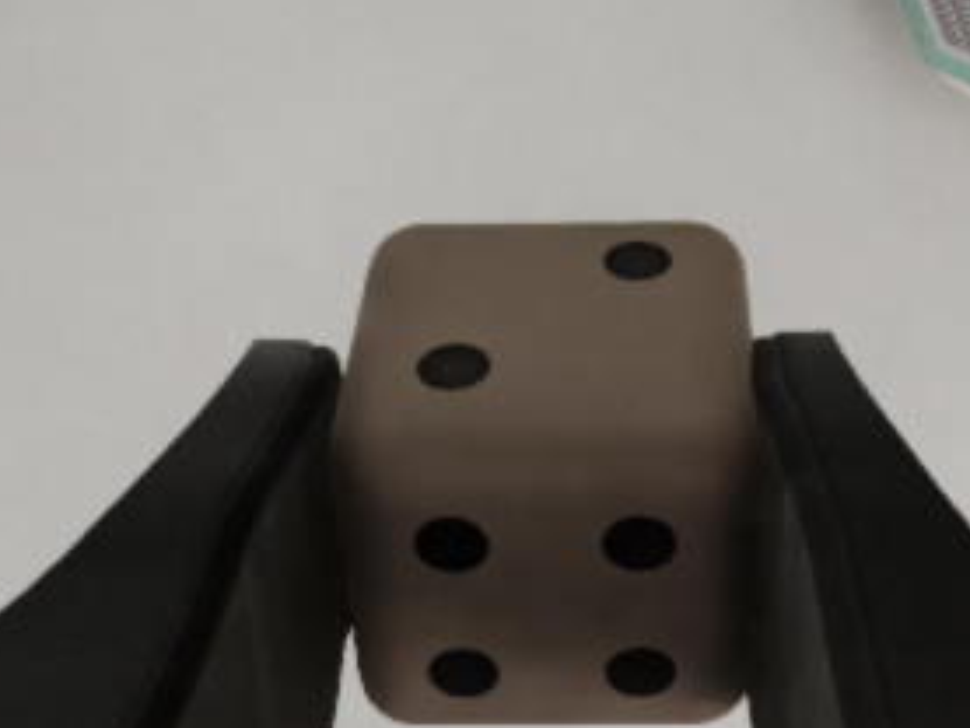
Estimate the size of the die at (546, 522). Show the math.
Real size ≈ 3.7 cm
Opposite edges: (546, 224), (546, 723)
Apparent size = 723 − 224 = 499 px
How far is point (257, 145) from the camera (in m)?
0.247
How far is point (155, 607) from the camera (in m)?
0.091
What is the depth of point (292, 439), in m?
0.109
